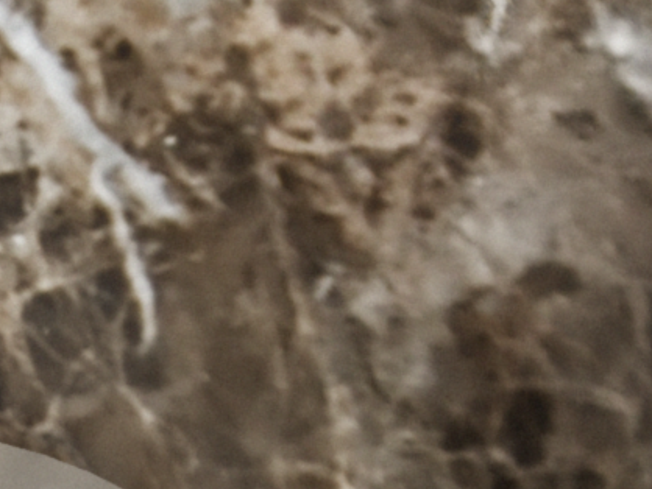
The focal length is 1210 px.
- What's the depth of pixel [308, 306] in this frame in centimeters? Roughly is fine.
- 17 cm
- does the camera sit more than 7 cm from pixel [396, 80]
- yes
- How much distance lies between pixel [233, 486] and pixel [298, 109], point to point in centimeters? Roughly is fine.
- 5 cm
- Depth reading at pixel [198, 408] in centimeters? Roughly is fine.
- 17 cm
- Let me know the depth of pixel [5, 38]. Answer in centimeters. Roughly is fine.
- 17 cm
